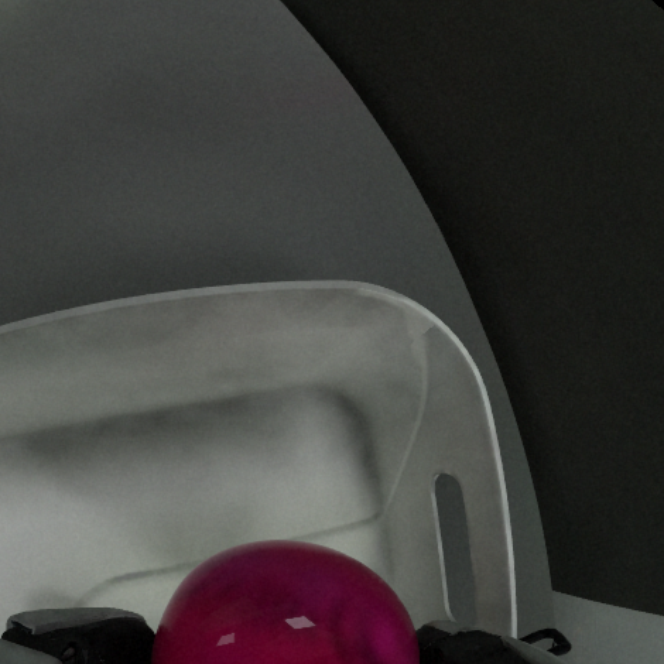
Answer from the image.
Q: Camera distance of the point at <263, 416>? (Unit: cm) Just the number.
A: 19.1
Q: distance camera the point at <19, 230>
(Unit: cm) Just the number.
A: 18.6
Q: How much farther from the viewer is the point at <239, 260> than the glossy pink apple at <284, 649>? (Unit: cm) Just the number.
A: 16.2
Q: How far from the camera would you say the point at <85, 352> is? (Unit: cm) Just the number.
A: 11.1
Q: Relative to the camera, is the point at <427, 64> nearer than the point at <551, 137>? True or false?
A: false
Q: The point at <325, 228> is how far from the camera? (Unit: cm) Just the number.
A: 24.9
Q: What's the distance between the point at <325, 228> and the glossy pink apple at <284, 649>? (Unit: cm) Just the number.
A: 23.2
